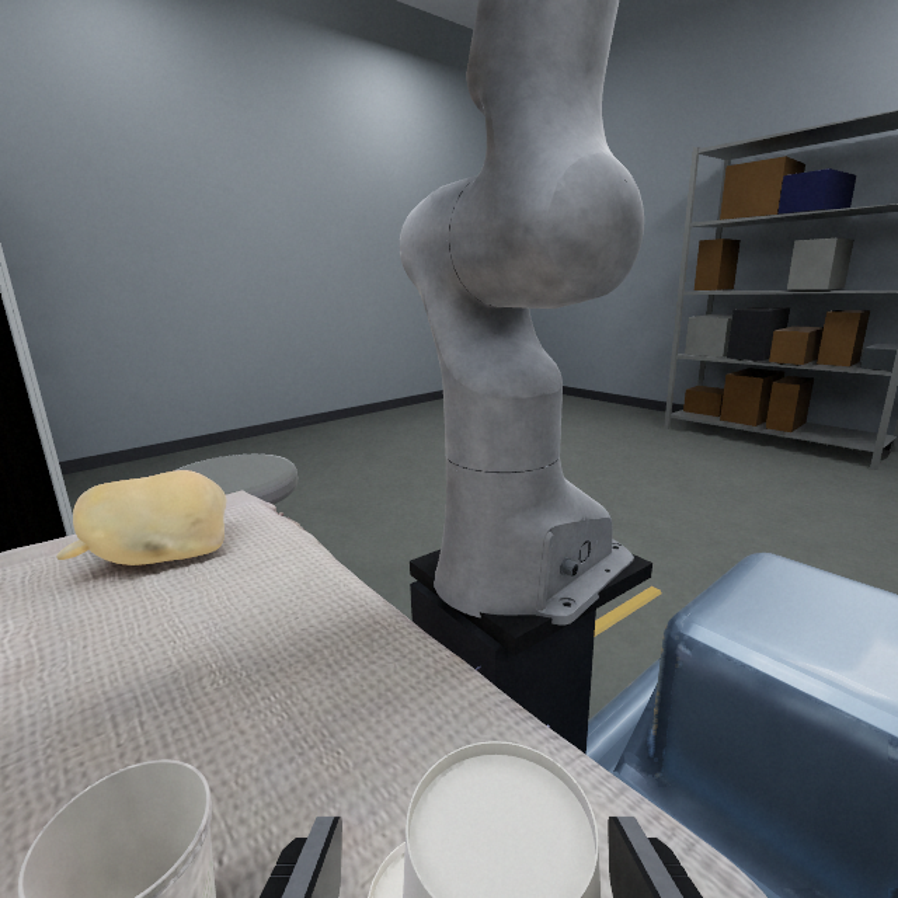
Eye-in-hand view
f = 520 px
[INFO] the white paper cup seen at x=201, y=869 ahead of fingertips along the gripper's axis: 0.08m.
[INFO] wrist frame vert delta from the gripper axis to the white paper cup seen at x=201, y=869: 0.06m down.
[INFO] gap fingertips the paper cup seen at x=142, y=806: 0.20m.
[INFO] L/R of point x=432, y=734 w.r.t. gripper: Left.
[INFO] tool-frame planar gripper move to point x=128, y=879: 0.17m left, 0.09m down.
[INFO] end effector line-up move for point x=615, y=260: 0.11m right, 0.26m up.
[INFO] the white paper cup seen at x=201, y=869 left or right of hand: Left.
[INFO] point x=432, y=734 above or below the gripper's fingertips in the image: Above.
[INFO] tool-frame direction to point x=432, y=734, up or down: Down.
